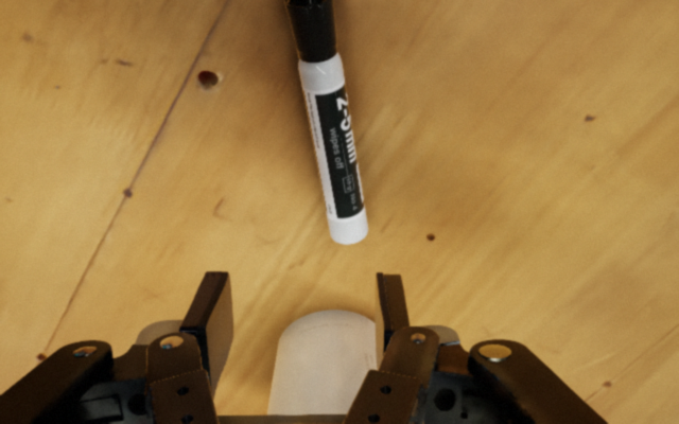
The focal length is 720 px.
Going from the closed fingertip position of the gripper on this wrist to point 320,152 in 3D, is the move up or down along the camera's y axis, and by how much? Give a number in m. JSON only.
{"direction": "up", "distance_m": 0.052}

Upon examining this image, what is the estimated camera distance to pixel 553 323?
399mm

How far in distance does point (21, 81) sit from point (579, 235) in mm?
267

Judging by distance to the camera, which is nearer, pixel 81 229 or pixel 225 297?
pixel 225 297

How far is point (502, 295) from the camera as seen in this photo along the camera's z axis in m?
0.38

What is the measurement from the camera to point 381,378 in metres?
0.15

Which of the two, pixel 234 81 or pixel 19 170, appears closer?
pixel 234 81

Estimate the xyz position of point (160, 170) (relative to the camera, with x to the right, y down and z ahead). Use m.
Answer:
(-0.080, -0.019, 0.321)

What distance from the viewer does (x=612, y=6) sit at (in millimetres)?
286

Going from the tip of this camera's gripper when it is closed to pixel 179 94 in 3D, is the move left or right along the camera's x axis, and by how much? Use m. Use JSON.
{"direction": "left", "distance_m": 0.056}

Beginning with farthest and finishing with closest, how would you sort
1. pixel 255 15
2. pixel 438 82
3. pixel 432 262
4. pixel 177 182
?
1. pixel 432 262
2. pixel 177 182
3. pixel 438 82
4. pixel 255 15

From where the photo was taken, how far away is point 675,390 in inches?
17.46

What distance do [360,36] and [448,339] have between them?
5.85 inches

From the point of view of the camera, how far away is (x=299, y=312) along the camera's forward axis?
1.252ft

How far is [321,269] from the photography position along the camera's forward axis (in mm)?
364

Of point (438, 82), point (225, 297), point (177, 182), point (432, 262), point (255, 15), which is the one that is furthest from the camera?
point (432, 262)

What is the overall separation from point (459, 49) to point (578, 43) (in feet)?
0.16

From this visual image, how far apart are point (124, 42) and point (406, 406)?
0.667 ft

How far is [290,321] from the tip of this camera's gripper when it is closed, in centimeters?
16.9

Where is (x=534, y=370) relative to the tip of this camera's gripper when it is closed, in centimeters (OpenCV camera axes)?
(5.3, 0.8, -6.2)

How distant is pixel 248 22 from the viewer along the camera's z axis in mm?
281

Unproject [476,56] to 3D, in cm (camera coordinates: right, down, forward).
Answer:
(5.7, -6.4, 29.6)

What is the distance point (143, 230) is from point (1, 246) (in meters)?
0.07

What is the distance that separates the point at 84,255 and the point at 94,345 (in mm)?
192

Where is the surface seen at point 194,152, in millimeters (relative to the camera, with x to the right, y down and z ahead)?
(-64, -26, 316)

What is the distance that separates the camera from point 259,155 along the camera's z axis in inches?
12.57

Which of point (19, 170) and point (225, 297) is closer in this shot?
point (225, 297)
